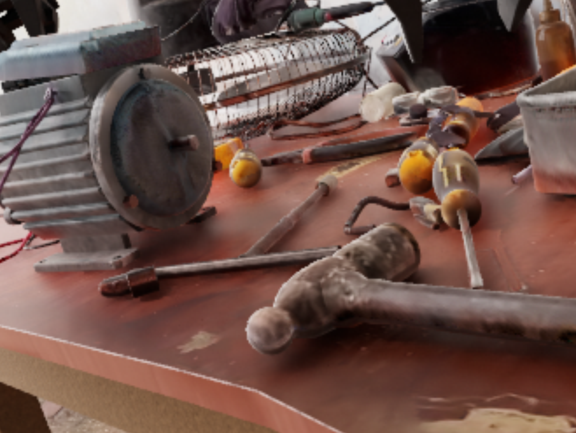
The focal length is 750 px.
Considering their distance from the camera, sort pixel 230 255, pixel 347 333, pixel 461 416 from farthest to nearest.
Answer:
pixel 230 255
pixel 347 333
pixel 461 416

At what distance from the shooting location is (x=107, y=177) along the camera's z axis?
46.4 cm

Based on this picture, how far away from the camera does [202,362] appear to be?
0.313 m

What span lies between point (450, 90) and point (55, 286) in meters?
0.451

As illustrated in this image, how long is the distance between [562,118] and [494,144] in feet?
0.442

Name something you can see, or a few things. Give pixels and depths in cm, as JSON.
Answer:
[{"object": "green handled soldering iron", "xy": [295, 23], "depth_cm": 83.0}]

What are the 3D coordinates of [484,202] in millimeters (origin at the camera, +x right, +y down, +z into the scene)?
(112, -8, 425)

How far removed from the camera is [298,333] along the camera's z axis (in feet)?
0.969

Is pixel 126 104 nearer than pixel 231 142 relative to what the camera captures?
Yes

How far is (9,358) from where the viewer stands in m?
0.581

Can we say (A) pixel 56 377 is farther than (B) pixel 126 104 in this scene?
Yes

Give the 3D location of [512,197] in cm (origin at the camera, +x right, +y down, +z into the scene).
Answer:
(12.7, -1.1, 42.1)

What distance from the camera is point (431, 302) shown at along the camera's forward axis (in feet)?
0.874

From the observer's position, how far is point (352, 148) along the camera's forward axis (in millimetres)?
627

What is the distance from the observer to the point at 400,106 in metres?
0.774

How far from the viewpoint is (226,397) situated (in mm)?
293

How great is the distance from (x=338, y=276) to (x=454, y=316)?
5.6cm

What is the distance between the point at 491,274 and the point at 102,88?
0.898ft
